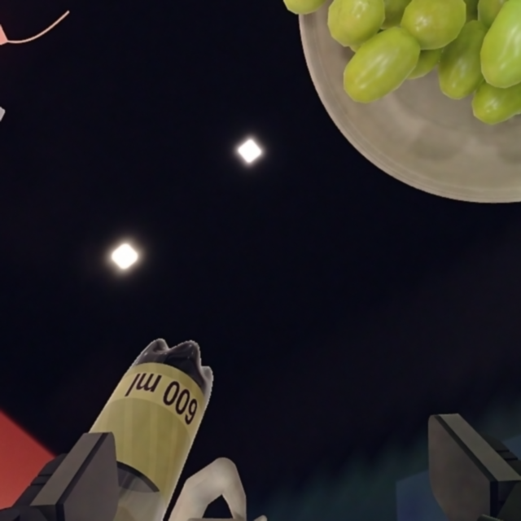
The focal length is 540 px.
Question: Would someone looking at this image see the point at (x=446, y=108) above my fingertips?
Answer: Yes.

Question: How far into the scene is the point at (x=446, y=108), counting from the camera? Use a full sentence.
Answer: Along the camera's viewing axis, the point at (x=446, y=108) is 293 mm out.

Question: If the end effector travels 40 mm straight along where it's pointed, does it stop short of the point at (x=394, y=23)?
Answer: Yes

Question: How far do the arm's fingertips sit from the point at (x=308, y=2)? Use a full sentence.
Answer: Right now, the point at (x=308, y=2) is 172 mm from the gripper tips.

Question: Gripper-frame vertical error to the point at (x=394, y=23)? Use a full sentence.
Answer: The tool-frame vertical offset from the gripper line to the point at (x=394, y=23) comes out to 138 mm up.

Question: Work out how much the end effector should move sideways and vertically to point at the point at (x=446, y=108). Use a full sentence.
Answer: To center the point at (x=446, y=108) on the tool axis, the gripper moves 100 mm right and 119 mm up.

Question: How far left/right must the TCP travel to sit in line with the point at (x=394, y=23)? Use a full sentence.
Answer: The left-right offset of the point at (x=394, y=23) with respect to the end effector is 51 mm right.

